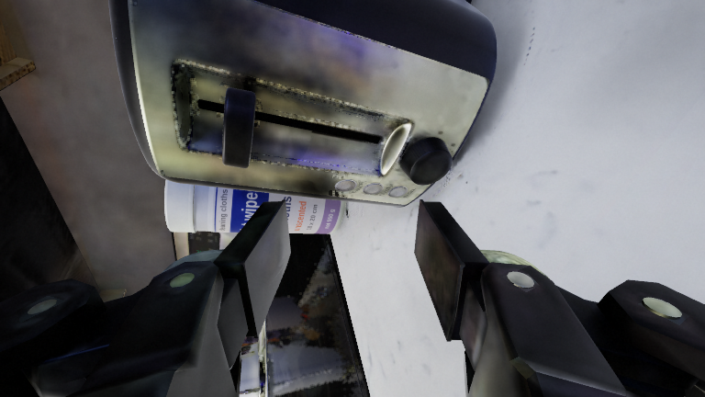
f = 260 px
Taking the spot at x=513, y=357 as the reference, the spot at x=569, y=102 is farther away by 0.093 meters.
Seen from the camera, the spot at x=588, y=205 lies at a depth of 0.116 meters.
The spot at x=173, y=334 appears at a camera distance of 0.035 meters.
